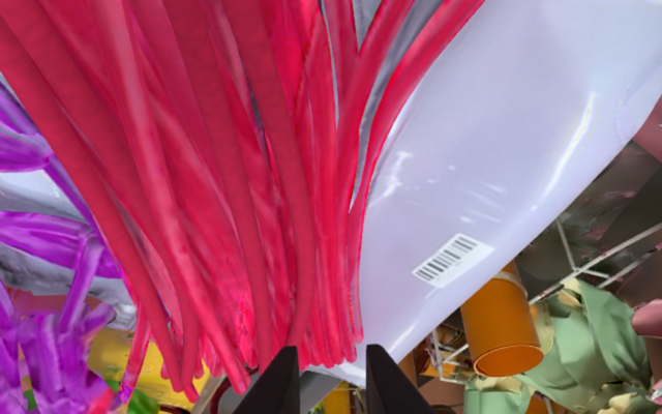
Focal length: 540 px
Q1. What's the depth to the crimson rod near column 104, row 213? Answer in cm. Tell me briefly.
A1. Close to 17.1 centimetres.

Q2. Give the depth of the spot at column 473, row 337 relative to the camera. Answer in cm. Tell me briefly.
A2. Around 79.5 centimetres.

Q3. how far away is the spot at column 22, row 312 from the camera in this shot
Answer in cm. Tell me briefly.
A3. 26.7 centimetres or so.

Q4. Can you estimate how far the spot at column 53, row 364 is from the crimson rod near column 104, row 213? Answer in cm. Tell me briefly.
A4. roughly 12.2 centimetres

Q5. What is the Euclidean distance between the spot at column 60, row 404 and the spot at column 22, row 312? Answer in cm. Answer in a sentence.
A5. It's about 4.9 centimetres.

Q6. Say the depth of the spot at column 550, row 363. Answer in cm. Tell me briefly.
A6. Looks like 82.4 centimetres.

